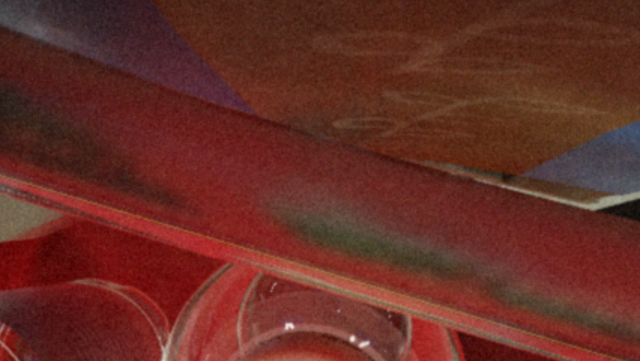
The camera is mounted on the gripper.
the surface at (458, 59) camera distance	20 cm
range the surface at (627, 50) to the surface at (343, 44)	6 cm
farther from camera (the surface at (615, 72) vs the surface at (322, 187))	the surface at (615, 72)
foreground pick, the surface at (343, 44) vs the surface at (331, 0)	the surface at (331, 0)
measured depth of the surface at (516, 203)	2 cm
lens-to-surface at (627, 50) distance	17 cm
